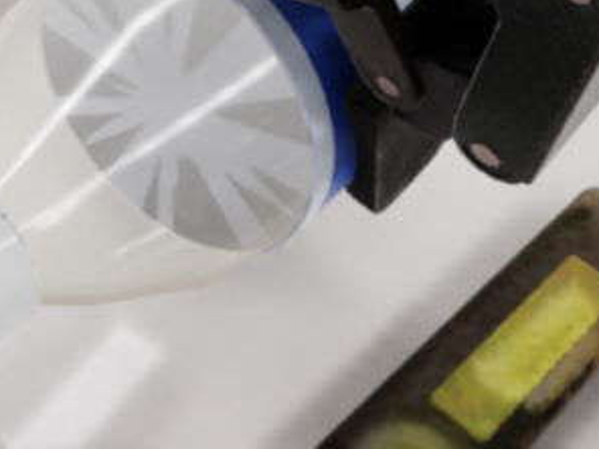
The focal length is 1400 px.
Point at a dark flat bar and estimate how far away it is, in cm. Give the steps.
Pixel: (506, 399)
Edge pixels: (462, 305), (564, 412)
Size in the image = √((564 - 462)² + (412 - 305)²) = 148 px
Actual size ≈ 2.6 cm
Distance from the camera = focal length · actual size / size in the image = 1400 · 2.6 / 148 = 24.6 cm
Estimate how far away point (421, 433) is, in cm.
23.4
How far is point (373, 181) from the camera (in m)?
0.237
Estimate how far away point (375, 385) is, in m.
0.256
